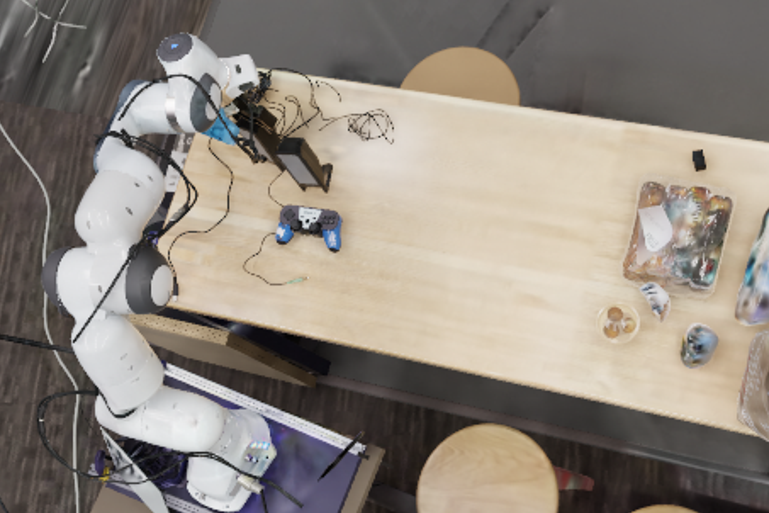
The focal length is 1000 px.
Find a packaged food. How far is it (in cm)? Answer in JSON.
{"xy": [688, 231], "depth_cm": 194.0}
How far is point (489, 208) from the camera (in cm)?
213.9
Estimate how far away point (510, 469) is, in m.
2.291
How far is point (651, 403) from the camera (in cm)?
195.9
